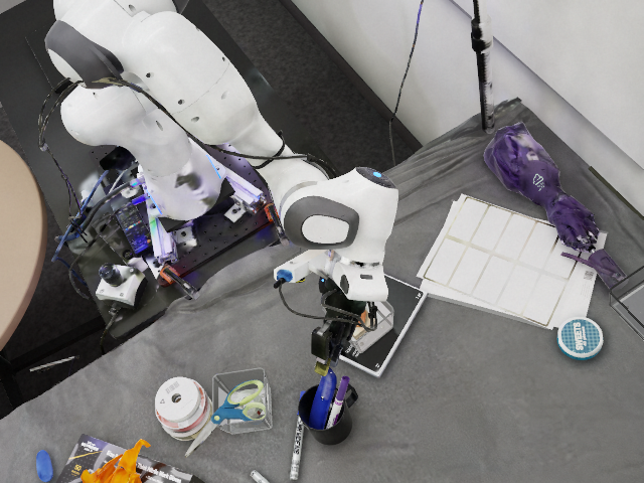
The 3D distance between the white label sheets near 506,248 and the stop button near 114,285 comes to 2.6 feet.
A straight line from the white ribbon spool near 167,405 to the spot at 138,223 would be 1.5 feet long.
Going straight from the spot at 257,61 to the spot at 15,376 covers 4.7 feet.
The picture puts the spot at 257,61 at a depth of 9.7 feet.
